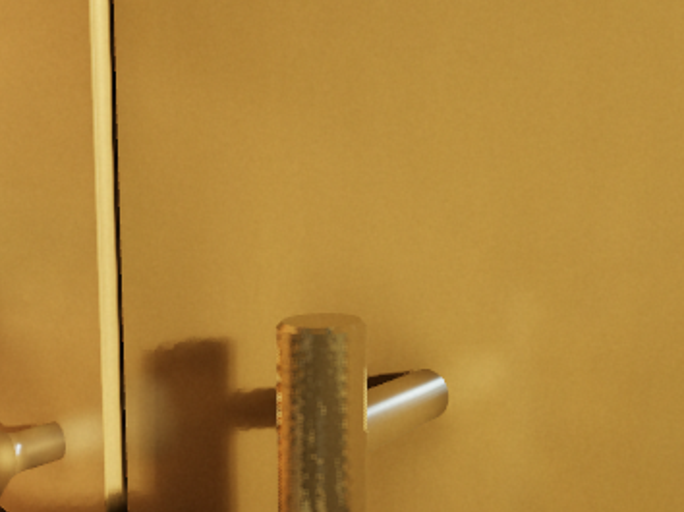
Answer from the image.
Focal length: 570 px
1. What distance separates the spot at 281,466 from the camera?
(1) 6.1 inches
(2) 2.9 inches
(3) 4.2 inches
(2) 2.9 inches
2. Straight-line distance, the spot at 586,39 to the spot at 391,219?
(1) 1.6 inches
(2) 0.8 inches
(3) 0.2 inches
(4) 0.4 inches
(1) 1.6 inches
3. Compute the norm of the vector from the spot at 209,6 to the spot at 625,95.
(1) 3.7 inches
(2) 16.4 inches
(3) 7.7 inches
(1) 3.7 inches
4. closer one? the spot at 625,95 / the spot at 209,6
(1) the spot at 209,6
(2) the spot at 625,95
(2) the spot at 625,95
